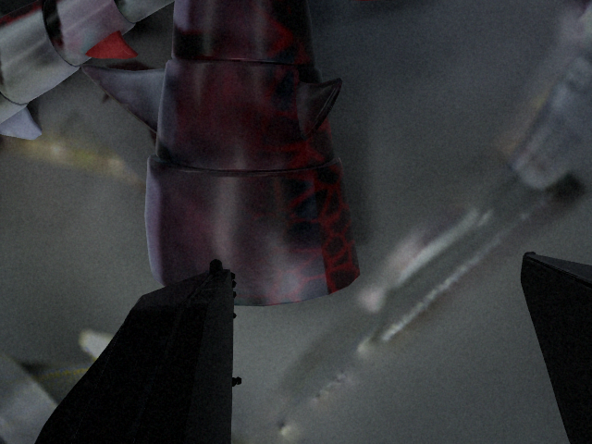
Input: does point 25,397 sit further than 10 centimetres away from the lens
Return a boolean.
Output: true
Input: How far back is point 259,371 relative to point 564,8, as seen by the camera, in cm?
Output: 5.0 centimetres
Input: Is point 213,380 at a shallower depth than point 65,202? Return a boolean.
Output: true
Input: the depth at point 564,19, in cm?
Output: 15.2 centimetres
Input: Less than 6 centimetres from the camera: is that where point 564,329 is? Return a boolean.
Output: false
